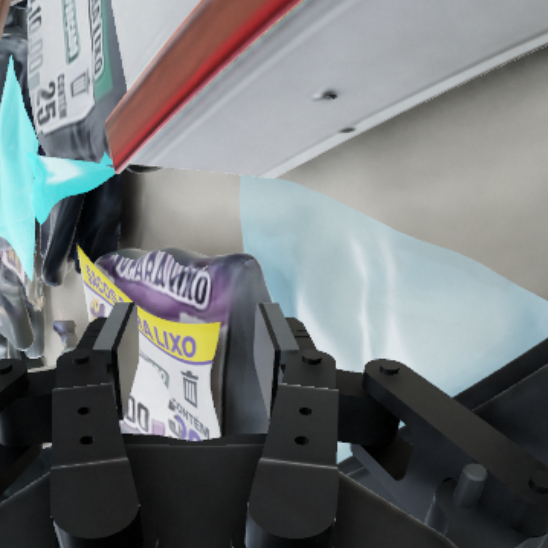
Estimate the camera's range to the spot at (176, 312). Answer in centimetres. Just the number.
20.5
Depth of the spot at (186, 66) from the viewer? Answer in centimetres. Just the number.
10.5
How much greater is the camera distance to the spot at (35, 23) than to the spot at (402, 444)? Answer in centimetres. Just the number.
13.7
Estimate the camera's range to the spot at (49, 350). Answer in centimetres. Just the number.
60.6
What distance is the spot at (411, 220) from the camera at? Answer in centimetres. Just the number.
15.0
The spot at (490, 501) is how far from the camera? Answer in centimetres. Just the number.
7.5
